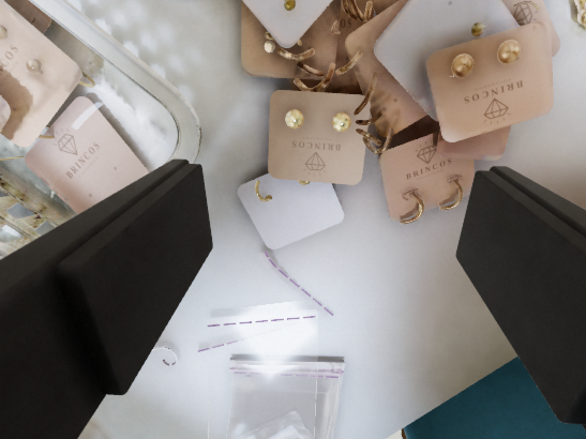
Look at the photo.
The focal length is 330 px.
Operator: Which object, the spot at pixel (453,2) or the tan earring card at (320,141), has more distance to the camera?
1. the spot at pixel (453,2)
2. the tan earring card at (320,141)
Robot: 2
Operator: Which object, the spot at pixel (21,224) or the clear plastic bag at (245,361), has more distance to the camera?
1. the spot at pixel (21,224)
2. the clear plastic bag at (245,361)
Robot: 2
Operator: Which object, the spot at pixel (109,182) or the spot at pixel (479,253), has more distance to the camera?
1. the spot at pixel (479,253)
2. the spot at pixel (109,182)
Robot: 2
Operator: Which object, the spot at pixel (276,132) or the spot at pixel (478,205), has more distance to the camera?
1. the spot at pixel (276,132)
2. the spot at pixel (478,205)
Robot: 1
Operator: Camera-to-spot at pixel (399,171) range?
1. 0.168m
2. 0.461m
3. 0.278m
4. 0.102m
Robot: 1
